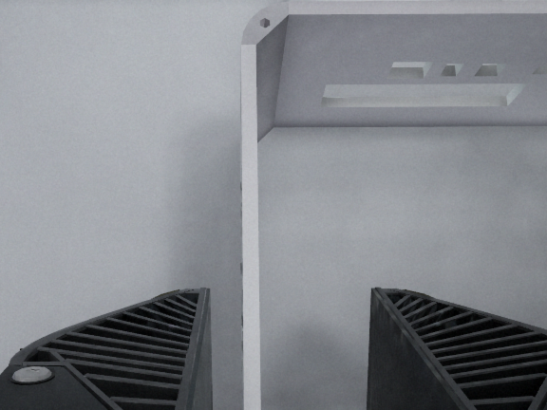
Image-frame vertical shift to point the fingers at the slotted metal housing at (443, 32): Up.
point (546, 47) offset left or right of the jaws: Right 2 inches.
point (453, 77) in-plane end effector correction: Right 2 inches; up 2 inches.
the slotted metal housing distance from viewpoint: 5 inches.
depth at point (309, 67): 6 inches.
